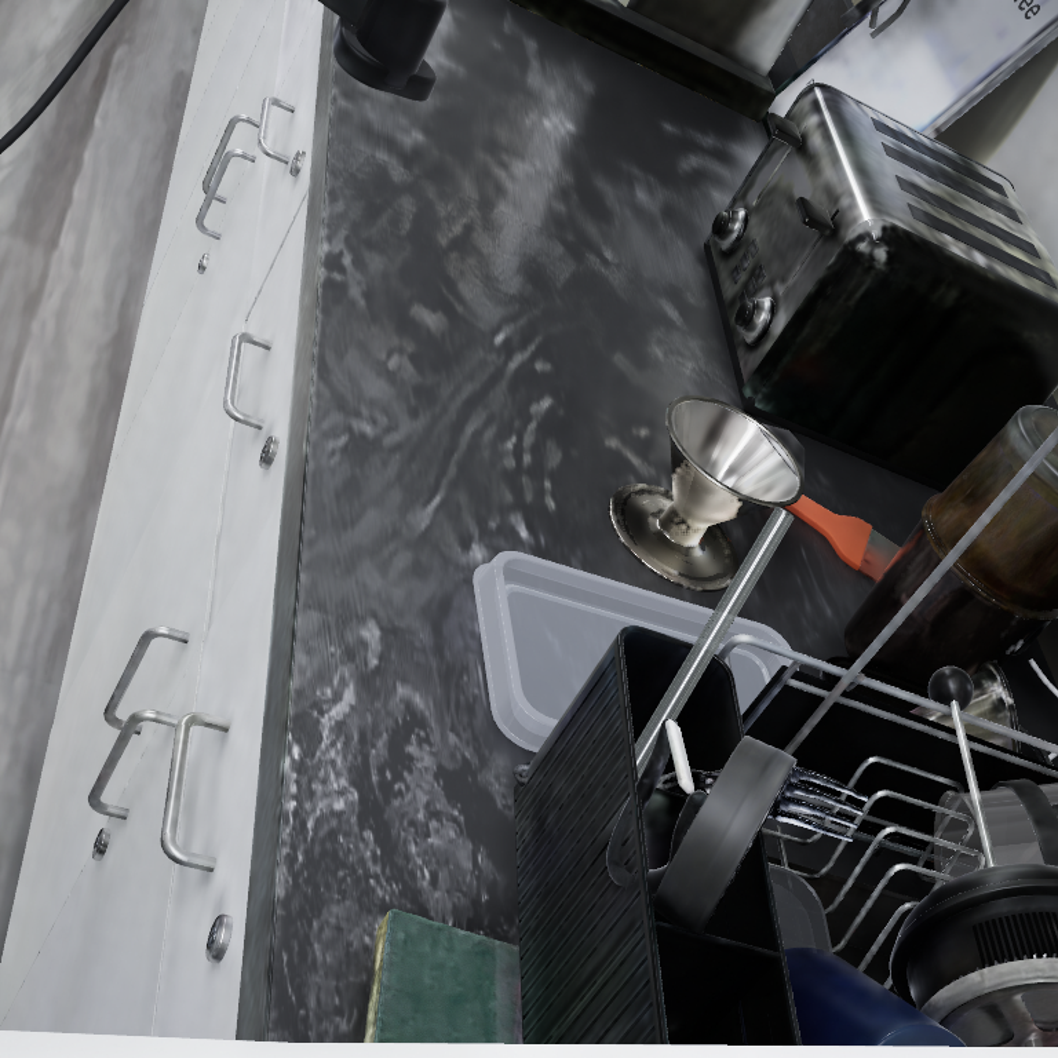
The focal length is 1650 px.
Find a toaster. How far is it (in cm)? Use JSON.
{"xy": [940, 289], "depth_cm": 125.9}
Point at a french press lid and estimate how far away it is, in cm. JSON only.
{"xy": [1050, 987], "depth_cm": 64.5}
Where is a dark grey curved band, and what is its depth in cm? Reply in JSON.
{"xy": [700, 842], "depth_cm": 61.1}
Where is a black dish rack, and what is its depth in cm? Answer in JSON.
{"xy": [911, 758], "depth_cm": 84.4}
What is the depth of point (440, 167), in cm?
134.8
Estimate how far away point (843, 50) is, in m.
1.799
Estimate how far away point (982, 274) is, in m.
1.265
